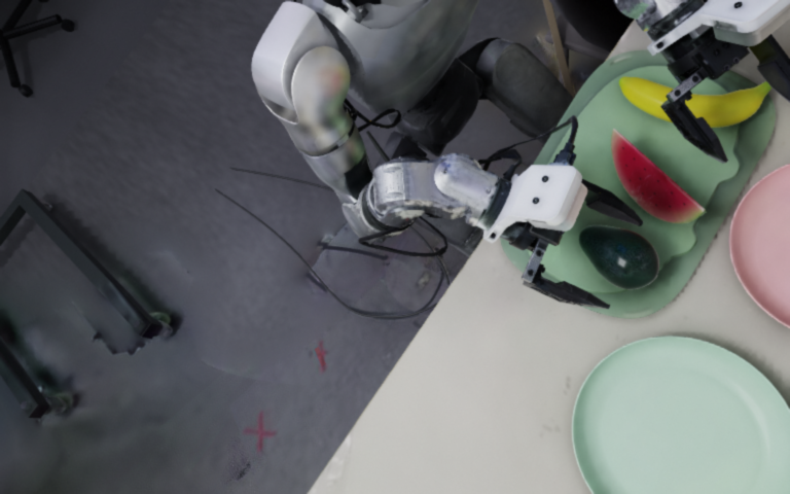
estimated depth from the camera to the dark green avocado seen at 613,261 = 55.6 centimetres.
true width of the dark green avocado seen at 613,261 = 5.5 centimetres.
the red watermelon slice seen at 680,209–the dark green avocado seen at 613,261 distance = 8.6 centimetres.
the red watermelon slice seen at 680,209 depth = 55.7 centimetres.
